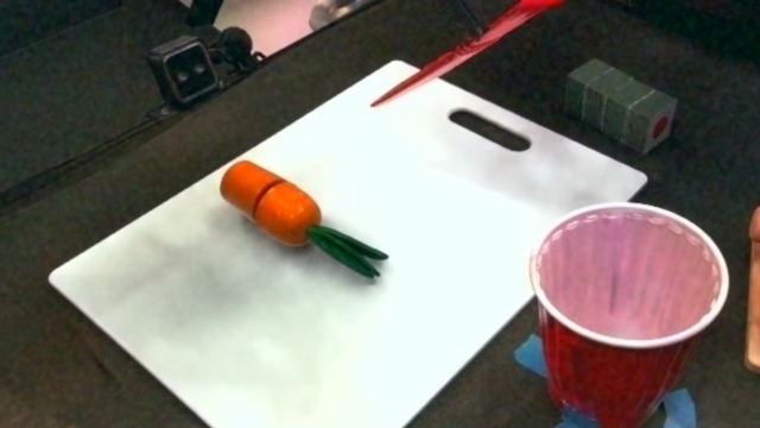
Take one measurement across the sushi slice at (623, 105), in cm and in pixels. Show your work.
Physical size ≈ 5.0 cm
Endpoints: (605, 134), (639, 82)
Apparent size = √((639 − 605)² + (134 − 82)²) = 62 px
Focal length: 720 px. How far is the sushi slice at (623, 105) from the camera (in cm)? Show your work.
Distance from the camera = focal length × physical size / apparent size = 720 × 5.0 / 62 = 58.1 cm
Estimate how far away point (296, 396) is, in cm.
43.5
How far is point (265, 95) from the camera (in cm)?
66.6
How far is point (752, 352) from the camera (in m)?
0.45
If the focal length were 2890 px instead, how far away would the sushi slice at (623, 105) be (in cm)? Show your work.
Distance from the camera = focal length × physical size / apparent size = 2890 × 5.0 / 62 = 233.1 cm
